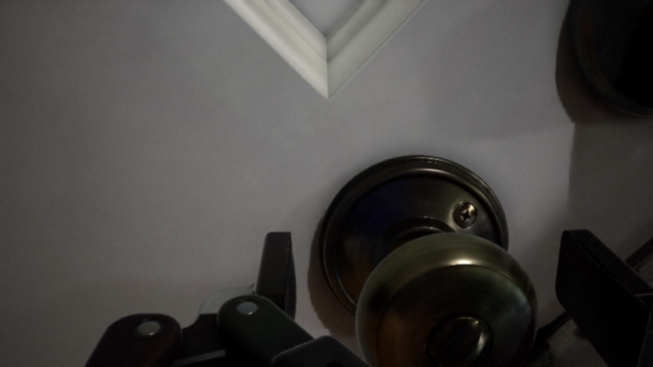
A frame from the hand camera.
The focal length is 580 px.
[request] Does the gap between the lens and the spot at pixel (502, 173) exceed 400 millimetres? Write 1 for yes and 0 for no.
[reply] 0
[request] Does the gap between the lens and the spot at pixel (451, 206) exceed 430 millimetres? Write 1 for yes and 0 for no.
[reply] 0
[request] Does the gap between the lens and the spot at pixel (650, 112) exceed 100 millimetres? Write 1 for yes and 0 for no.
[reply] 1
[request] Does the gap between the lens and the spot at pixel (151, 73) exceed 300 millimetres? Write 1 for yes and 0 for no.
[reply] 0
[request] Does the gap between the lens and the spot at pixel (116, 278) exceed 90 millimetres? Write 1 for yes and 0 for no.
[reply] 1
